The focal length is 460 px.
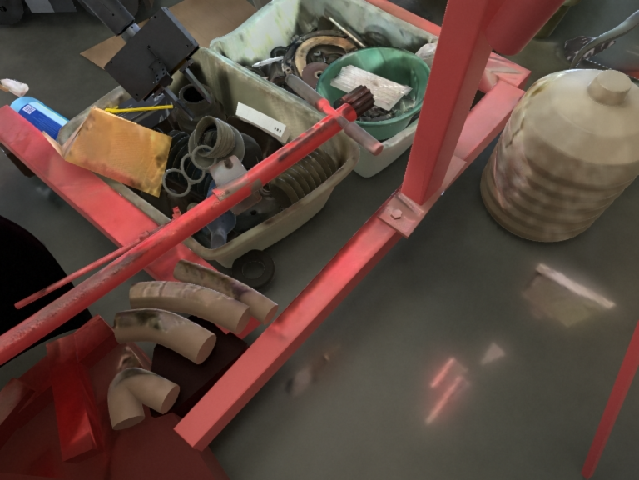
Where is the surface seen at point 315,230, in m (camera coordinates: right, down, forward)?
(-0.008, -0.022, 1.041)

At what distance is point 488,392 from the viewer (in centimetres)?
86.2

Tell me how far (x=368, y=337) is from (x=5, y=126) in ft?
2.89

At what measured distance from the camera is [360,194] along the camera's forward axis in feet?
3.58

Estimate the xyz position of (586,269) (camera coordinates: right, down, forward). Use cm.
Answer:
(57.5, 6.4, 98.9)

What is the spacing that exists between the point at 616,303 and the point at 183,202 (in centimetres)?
93.9

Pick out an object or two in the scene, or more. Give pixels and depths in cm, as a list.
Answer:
- beige plastic bin (269, 227): 86.2 cm
- beige jug (535, 191): 88.7 cm
- red metal bar (224, 197): 78.8 cm
- curved tan cylinder (230, 293): 72.9 cm

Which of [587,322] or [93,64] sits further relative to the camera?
[93,64]

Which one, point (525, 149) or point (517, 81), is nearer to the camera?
point (525, 149)

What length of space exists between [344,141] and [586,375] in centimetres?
65.5

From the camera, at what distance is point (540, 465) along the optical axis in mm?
800

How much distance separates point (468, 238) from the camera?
1029mm

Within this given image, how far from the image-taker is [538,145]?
0.82 metres

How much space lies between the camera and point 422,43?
44.26 inches

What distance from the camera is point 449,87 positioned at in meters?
0.63

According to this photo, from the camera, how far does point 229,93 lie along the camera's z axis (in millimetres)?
1105

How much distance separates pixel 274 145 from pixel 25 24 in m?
1.00

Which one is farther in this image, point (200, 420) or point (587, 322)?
point (587, 322)
